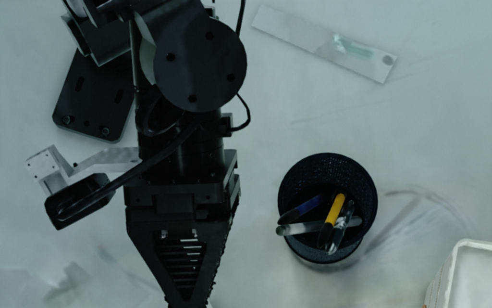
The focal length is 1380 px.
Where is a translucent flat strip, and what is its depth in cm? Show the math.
Location: (284, 23)
Edge pixels: (257, 11), (390, 70)
Span in the image = sqrt((390 - 257)^2 + (70 - 11)^2) = 145 px
Actual span ≈ 14.2 cm
Depth = focal length * actual span / span in the image = 1380 * 14.2 / 145 = 135.1 cm
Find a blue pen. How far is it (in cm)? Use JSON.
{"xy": [292, 216], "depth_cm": 119.8}
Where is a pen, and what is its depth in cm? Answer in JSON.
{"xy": [284, 230], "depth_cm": 117.9}
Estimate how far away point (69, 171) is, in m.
0.923
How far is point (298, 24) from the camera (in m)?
1.353
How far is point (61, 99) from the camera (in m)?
1.321
